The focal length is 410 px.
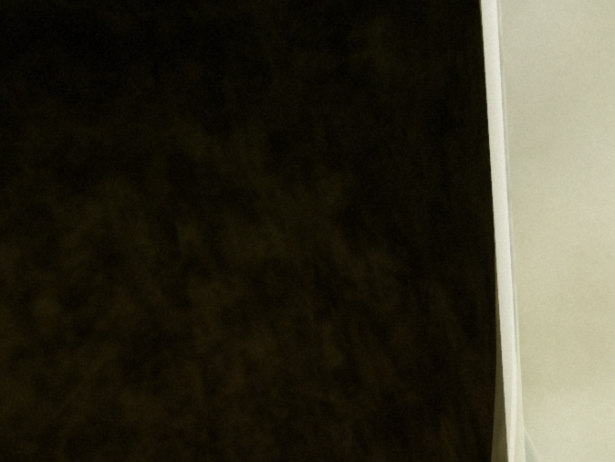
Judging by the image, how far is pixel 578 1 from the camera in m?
0.137

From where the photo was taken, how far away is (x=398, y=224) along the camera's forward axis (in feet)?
0.118

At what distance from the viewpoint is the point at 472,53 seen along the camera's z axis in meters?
0.020

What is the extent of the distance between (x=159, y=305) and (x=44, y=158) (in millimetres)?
19

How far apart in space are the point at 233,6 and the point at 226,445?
0.165ft

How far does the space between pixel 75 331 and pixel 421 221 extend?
36mm

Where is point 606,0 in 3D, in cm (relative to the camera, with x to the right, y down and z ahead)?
(10.5, -8.2, 13.3)

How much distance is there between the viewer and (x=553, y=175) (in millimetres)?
156

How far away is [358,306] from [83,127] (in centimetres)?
3.4

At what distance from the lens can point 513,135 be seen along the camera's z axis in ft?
0.525

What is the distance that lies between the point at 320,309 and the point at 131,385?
23 mm

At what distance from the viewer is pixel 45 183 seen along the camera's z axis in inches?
1.62

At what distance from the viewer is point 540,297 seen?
6.68 inches

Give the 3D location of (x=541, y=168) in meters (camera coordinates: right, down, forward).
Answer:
(0.094, -0.026, 0.157)

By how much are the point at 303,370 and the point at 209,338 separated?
12 mm

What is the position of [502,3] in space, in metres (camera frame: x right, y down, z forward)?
(0.077, -0.090, 0.151)

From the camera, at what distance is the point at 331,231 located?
0.043 m

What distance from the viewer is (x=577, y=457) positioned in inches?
6.99
